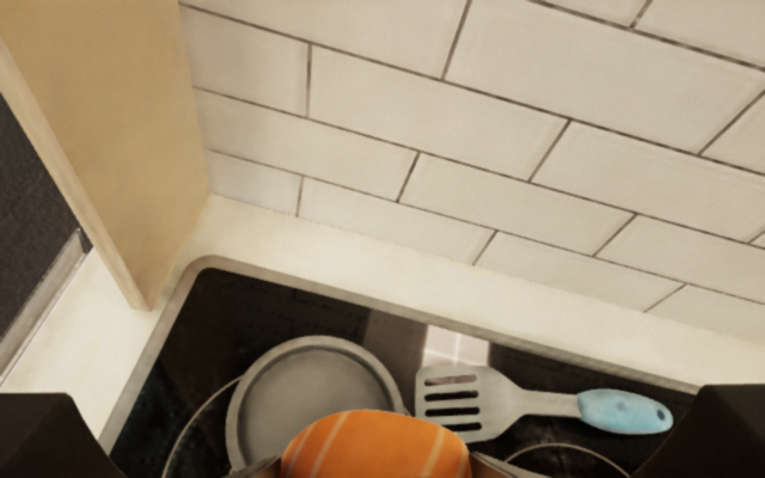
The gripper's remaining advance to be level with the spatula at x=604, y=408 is 59mm.
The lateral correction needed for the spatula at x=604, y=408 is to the right.
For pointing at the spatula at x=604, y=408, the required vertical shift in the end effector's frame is down.
